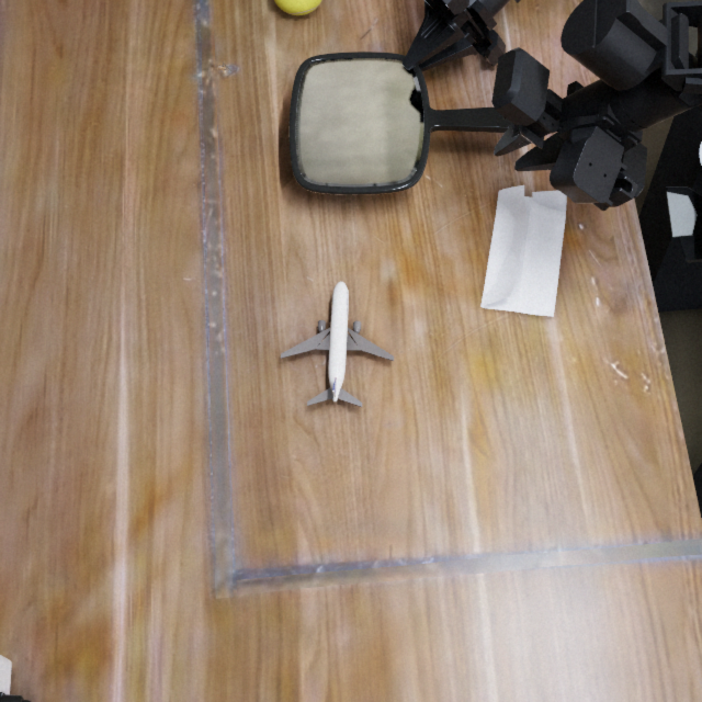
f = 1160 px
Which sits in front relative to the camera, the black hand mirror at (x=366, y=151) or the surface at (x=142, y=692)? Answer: The surface at (x=142, y=692), by the look of it.
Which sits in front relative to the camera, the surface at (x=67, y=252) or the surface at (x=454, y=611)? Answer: The surface at (x=454, y=611), by the look of it.
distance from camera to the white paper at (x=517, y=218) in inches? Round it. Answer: Approximately 50 in.
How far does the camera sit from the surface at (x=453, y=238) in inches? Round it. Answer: About 50 in from the camera.
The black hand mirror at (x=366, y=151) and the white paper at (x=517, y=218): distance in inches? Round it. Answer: That's roughly 7 in.
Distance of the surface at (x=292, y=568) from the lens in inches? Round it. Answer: It's about 44 in away.
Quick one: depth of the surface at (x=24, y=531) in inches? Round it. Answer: I'd estimate 45 in.
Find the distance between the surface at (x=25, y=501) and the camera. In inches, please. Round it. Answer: 45 in, roughly.
